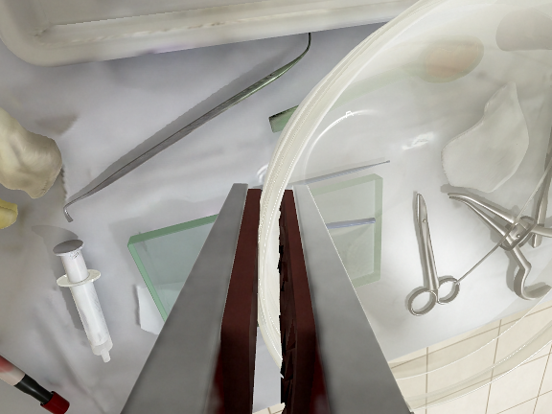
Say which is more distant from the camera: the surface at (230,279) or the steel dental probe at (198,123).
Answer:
steel dental probe at (198,123)
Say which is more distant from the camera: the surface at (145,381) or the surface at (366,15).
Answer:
surface at (366,15)
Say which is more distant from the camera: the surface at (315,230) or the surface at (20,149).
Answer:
surface at (20,149)
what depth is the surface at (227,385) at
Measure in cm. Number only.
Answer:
3.6
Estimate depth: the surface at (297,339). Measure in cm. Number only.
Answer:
3.3
